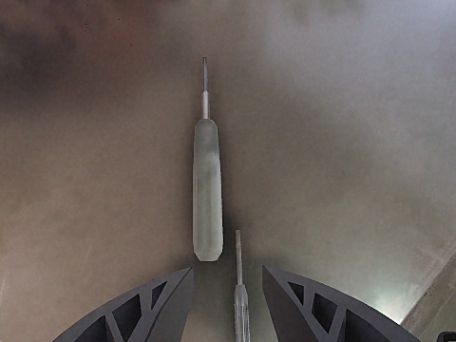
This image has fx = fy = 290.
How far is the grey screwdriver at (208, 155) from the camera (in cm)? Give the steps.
Actual size ≈ 7.9 cm
Edges: (208, 93), (208, 261)
Size in pixels = 261 - 93 = 168 px
Depth = focal length · actual size / size in pixels = 290 · 7.9 / 168 = 13.6 cm
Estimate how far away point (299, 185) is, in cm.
14.3
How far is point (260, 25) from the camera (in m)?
0.154
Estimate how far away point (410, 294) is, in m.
0.137
